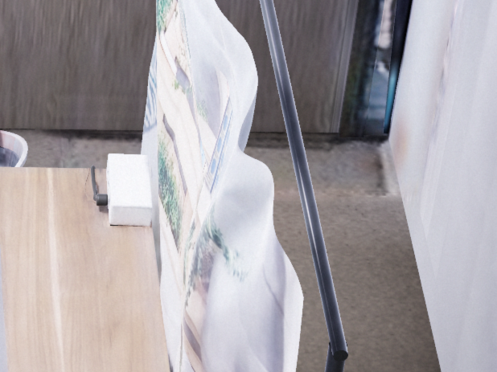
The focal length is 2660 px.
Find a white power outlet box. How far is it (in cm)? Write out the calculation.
Location: (129, 202)
Edge pixels: (107, 191), (151, 188)
Apparent size = √((151 − 107)² + (191 − 188)²) = 44 px
True size ≈ 7.4 cm
Depth = focal length × true size / apparent size = 2660 × 7.4 / 44 = 447.4 cm
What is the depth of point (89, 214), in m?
4.53
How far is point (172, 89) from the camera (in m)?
4.26
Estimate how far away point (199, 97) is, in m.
3.84
